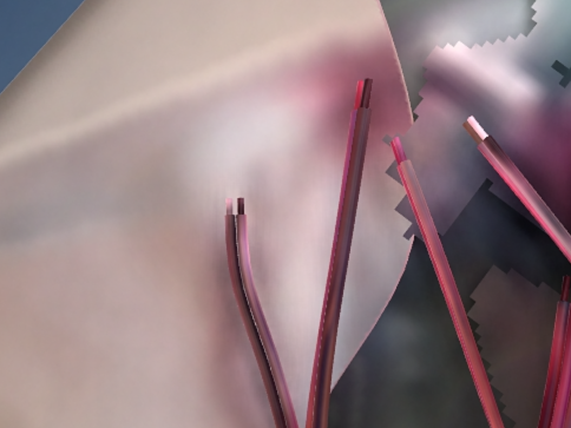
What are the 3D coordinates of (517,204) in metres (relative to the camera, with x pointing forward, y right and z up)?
(0.141, 0.033, 0.001)

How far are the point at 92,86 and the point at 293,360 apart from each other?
48mm

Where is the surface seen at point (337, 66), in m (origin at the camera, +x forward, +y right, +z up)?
(0.143, 0.008, 0.021)

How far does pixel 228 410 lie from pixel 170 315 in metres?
0.016

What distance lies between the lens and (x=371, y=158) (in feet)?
0.466

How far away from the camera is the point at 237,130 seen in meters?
0.142

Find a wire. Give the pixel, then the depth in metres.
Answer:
(320,369), 0.108 metres

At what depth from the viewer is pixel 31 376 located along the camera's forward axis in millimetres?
140

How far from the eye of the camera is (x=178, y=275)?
5.55 inches

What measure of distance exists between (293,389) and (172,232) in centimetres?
2.8

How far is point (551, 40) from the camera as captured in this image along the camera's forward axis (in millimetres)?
143

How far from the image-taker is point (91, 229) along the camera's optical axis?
14.1 centimetres

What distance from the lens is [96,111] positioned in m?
0.142

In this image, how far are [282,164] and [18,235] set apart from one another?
0.038 meters

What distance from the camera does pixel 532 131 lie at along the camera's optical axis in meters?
0.142
